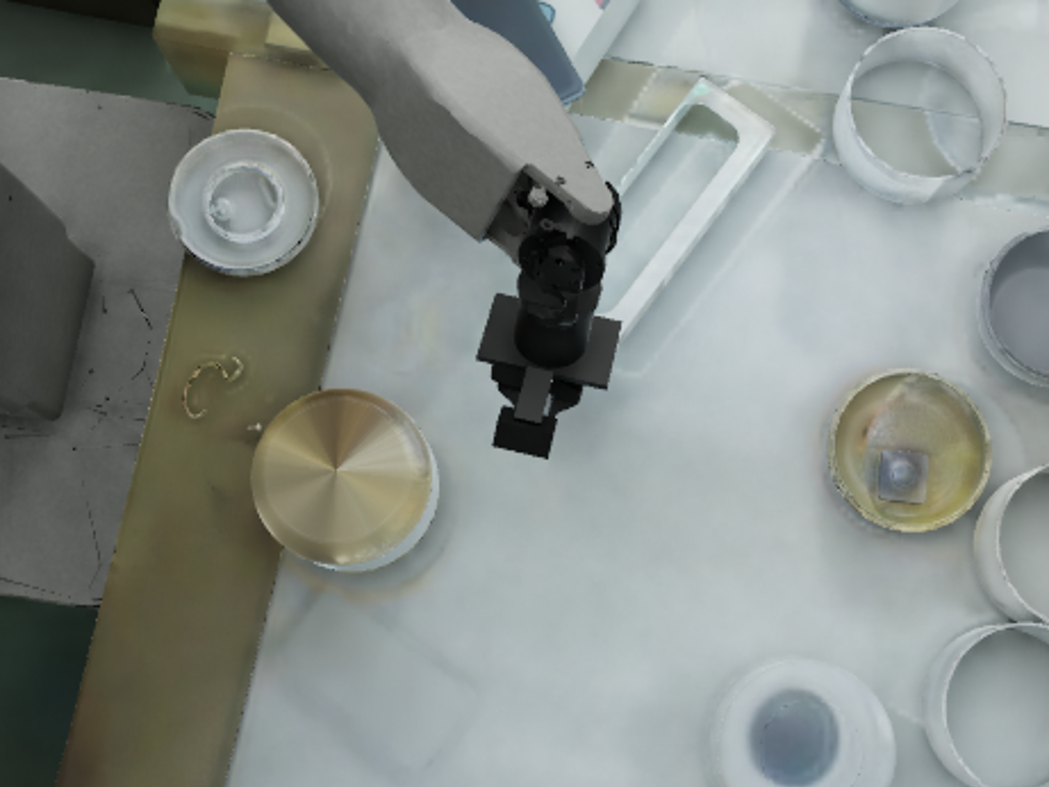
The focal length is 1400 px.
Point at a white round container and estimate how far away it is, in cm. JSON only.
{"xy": [804, 765], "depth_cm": 109.3}
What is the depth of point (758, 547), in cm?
120.8
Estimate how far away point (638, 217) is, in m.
1.260
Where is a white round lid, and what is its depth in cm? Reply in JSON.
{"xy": [237, 208], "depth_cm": 125.1}
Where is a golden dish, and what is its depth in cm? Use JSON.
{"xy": [890, 449], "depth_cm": 122.5}
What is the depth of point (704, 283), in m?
1.251
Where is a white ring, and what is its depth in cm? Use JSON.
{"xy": [990, 517], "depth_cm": 117.9}
